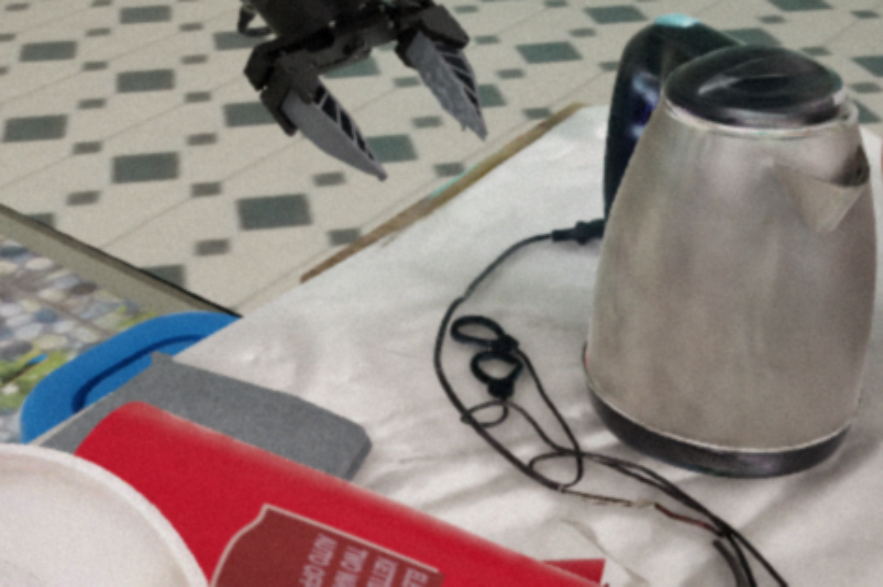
**Question:** Looking at this picture, how long is the steel kettle @ (685,328)? Reply in plain English.
**Answer:** The actual length of the steel kettle @ (685,328) is close to 9.7 in.

**Question:** Grasp planning: width of the steel kettle @ (685,328)? Reply in plain English.
**Answer:** Side to side, the width of the steel kettle @ (685,328) is about 5.9 in.

**Question:** What is the Euclidean distance between the steel kettle @ (685,328) and the black power cord @ (595,236)? Reply in plain English.
**Answer:** Going straight from the steel kettle @ (685,328) to the black power cord @ (595,236) covers 11.0 in.

